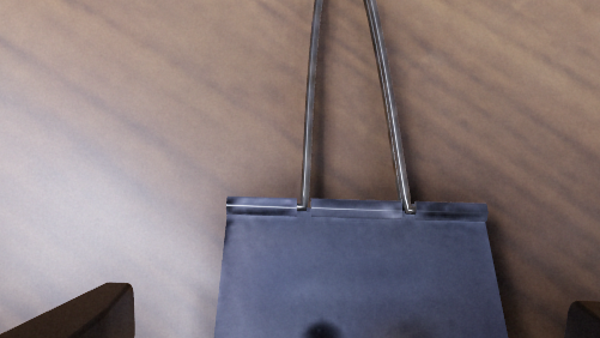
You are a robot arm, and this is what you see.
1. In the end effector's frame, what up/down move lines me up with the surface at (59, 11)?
up by 4.6 cm
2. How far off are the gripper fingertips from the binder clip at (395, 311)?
1.3 cm
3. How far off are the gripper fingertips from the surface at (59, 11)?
9.5 cm
